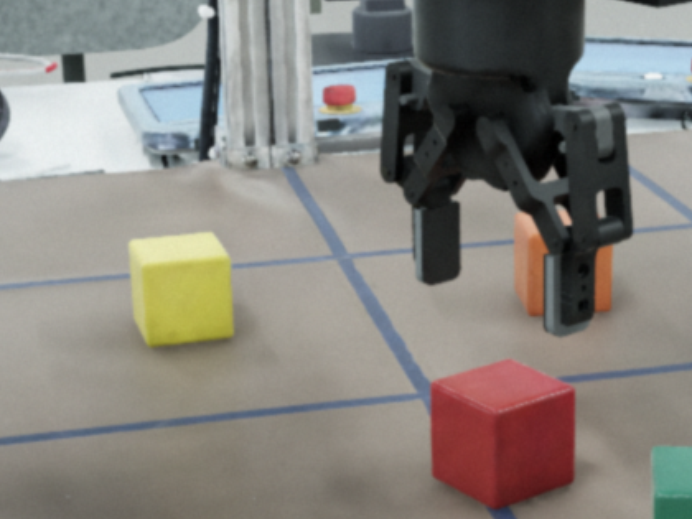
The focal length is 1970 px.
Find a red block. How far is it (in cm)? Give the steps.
Position in the image: (526, 420)
Edge pixels: (430, 434), (574, 434)
Size in pixels = 574 − 430 = 144 px
True size ≈ 6.7 cm
Depth = focal length × true size ÷ size in pixels = 1970 × 6.7 ÷ 144 = 91.7 cm
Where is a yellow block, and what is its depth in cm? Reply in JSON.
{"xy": [200, 289], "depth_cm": 109.0}
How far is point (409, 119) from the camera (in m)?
0.916
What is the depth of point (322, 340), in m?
1.105
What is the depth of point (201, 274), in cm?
108.7
